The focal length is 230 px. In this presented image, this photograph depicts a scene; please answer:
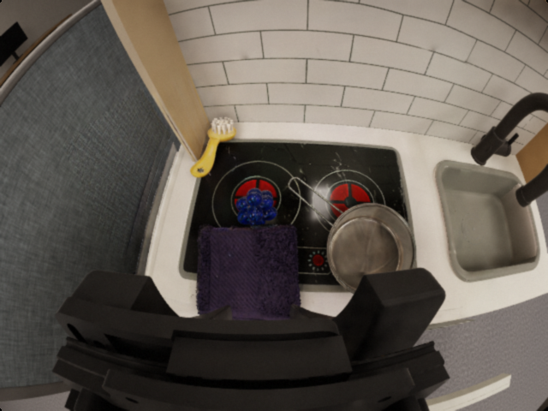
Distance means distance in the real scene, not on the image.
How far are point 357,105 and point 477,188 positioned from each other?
0.282m

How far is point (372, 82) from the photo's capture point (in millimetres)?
246

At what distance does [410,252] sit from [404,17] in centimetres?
24.7

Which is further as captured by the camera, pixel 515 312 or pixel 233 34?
pixel 515 312

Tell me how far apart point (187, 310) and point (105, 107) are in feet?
0.944

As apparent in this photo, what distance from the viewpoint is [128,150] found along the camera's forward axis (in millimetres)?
315

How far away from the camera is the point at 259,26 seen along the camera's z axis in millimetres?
194

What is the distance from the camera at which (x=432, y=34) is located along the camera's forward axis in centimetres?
16.4

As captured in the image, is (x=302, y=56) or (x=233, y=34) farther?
(x=302, y=56)

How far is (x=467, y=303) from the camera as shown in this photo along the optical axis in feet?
0.683

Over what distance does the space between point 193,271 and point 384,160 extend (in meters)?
0.280

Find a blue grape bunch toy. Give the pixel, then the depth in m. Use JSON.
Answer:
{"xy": [256, 211], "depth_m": 0.246}

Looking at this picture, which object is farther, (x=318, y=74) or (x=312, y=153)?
(x=312, y=153)

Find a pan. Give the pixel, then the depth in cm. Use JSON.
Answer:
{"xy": [378, 237], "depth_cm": 24.9}

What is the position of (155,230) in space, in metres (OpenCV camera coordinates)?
(-0.154, 0.033, 0.277)

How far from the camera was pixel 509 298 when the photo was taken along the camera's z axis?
19.7 centimetres

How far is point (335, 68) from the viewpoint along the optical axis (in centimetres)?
23.7

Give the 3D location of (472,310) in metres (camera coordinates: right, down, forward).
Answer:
(0.254, 0.134, 0.203)

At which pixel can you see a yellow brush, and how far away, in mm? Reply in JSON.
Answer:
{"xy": [218, 135], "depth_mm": 306}

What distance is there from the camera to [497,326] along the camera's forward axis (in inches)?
25.57
